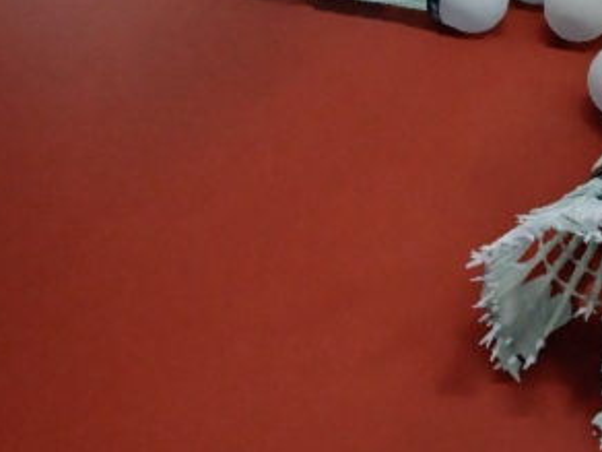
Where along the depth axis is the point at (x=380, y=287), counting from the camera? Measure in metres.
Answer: ~0.261 meters.
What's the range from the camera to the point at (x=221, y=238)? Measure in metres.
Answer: ~0.283 meters.
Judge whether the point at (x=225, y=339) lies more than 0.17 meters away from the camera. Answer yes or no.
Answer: Yes.
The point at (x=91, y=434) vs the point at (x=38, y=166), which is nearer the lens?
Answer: The point at (x=91, y=434).
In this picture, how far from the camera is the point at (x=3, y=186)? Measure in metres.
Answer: ~0.313 meters.
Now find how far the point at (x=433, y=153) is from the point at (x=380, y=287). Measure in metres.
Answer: ~0.058 meters.
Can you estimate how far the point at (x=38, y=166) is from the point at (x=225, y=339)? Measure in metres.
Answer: ~0.103 meters.
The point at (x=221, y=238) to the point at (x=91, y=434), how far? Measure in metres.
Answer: ~0.069 meters.
